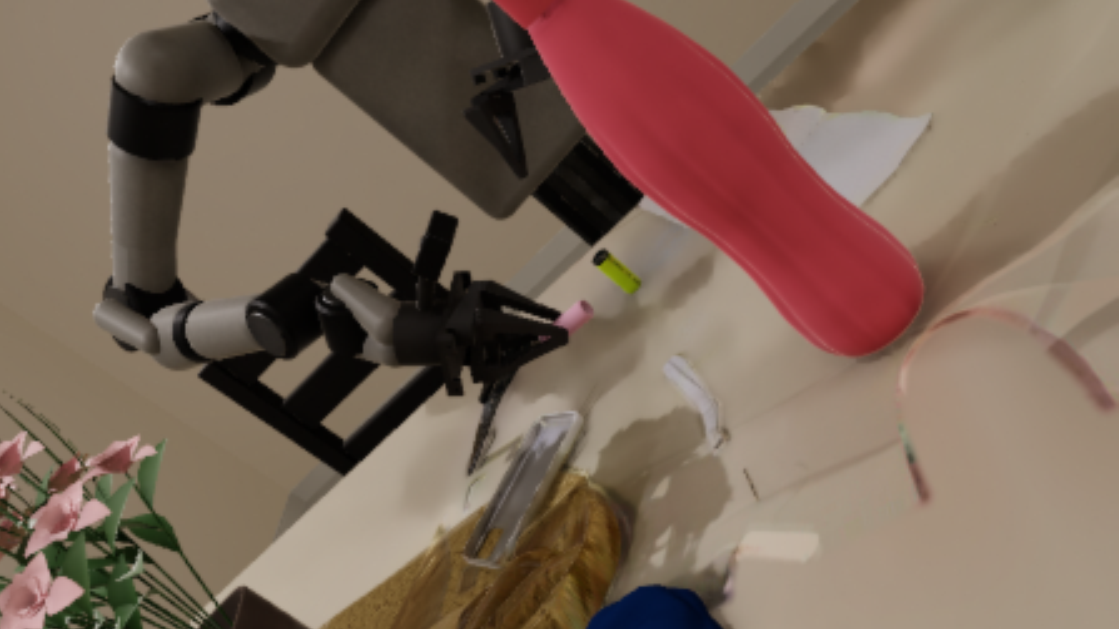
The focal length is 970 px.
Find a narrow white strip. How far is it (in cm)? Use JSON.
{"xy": [674, 369], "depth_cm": 74.5}
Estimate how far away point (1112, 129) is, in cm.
52.7
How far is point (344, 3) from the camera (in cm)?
98.7
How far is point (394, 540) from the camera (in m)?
1.002
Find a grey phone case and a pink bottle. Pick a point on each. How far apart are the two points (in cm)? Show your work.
Grey phone case: pixel (544, 452), depth ≈ 83.7 cm
Pink bottle: pixel (602, 41), depth ≈ 48.5 cm
Offset in the image plane ≈ 22.9 cm
Depth offset = 83.7 - 48.5 = 35.2 cm
Total distance = √(offset in the image plane² + depth offset²) = √(22.9² + 35.2²) = 42.0 cm
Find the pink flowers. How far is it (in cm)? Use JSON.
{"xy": [56, 607], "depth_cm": 58.6}
